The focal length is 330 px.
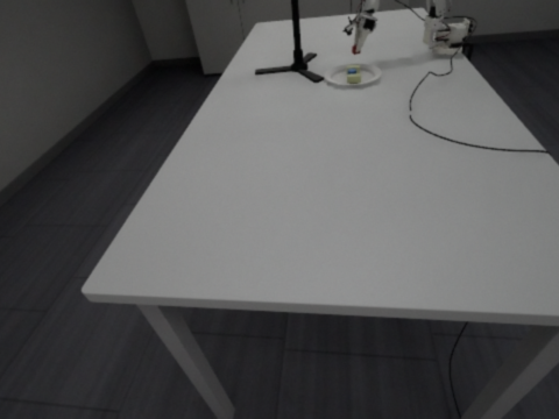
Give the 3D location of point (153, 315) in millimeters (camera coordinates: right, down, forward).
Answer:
(-227, 191, 597)

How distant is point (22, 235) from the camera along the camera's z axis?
175.9cm

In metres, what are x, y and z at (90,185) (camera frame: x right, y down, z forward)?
(-1.164, -0.148, 2.047)

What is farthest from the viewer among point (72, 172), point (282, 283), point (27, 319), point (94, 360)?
point (72, 172)

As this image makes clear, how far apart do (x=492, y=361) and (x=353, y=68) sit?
1.02 meters

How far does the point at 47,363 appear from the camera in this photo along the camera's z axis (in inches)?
47.43

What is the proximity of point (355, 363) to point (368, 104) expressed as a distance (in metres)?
0.81

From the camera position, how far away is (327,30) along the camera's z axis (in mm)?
1436

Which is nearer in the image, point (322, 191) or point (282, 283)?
point (282, 283)

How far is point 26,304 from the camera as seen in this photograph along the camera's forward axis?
1.42m

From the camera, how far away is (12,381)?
117.0 cm

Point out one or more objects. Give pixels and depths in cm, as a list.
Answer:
- white dish (373, 72): 102.0 cm

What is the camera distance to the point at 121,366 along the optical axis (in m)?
1.17

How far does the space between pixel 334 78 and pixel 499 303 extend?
0.81 m

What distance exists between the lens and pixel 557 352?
1.692 ft

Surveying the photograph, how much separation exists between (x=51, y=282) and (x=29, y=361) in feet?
1.23

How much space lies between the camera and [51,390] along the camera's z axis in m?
1.13

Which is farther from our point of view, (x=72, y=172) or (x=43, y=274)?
(x=72, y=172)
